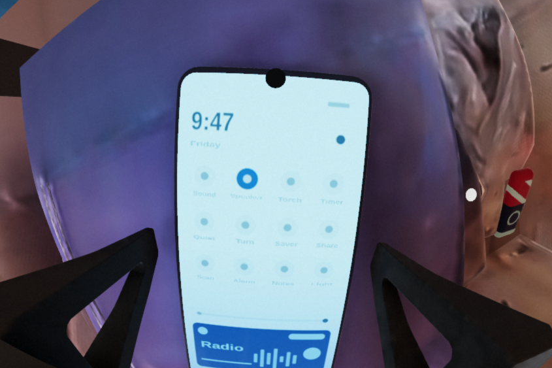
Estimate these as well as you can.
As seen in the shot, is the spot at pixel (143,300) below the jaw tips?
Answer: Yes
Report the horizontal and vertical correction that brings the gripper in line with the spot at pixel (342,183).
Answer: Right 3 cm; up 3 cm
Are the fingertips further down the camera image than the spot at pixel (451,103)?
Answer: Yes
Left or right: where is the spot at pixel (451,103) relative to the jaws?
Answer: Right
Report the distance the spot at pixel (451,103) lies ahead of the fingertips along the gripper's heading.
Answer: 5 cm
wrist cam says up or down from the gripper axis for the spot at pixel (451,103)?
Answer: Up
